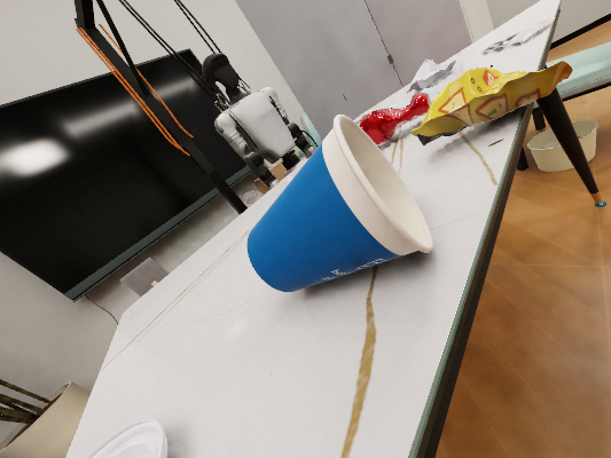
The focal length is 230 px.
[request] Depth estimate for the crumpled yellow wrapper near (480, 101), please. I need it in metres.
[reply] 0.170 metres.
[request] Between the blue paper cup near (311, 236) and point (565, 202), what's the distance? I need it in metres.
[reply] 1.372 metres.
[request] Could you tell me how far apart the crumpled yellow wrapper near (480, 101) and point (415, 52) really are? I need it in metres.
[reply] 1.470 metres.
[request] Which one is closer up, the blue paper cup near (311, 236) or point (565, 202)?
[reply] The blue paper cup near (311, 236).
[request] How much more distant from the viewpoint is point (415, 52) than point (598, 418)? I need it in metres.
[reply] 0.779 metres.
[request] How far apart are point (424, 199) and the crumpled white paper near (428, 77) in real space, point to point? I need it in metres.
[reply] 0.573 metres.
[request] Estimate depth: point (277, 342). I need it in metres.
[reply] 0.144 metres.
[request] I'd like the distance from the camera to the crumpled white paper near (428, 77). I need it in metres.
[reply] 0.553 metres.
